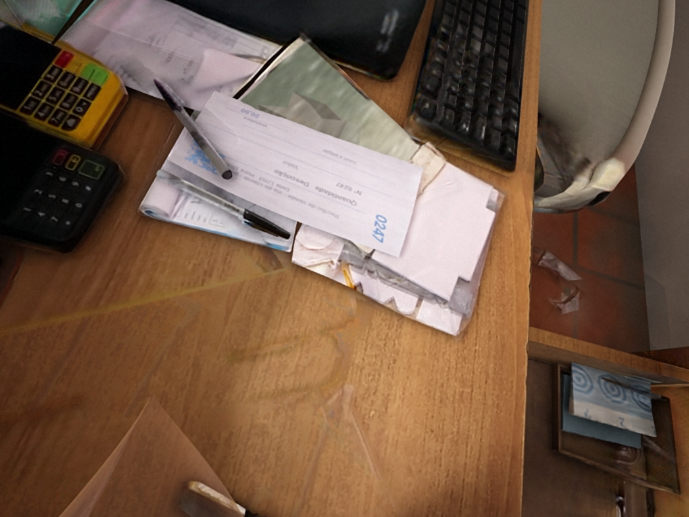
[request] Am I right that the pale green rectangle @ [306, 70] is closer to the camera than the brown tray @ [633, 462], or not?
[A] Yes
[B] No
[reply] A
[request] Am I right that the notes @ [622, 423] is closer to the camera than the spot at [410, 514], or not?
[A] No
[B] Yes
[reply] A
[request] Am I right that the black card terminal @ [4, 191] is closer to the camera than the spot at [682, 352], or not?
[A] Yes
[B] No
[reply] A
